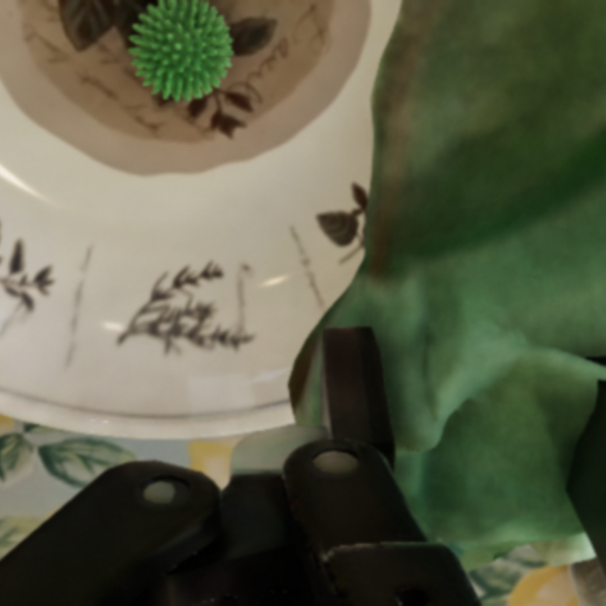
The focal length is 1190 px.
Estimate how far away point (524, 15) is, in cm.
16.1
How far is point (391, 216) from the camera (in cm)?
17.3
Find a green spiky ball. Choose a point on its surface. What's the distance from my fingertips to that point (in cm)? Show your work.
Where the fingertips would meet: at (460, 393), depth ≈ 17.4 cm
Green spiky ball: at (186, 32), depth ≈ 43.3 cm
Forward = object depth - fingertip depth = 43.3 - 17.4 = 25.9 cm
Right of the fingertips ≈ -6.1 cm
Down from the fingertips ≈ -11.1 cm
Distance = √(forward² + right² + down²) = √(25.9² + (-6.1)² + (-11.1)²) = 28.8 cm
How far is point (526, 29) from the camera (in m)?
0.161
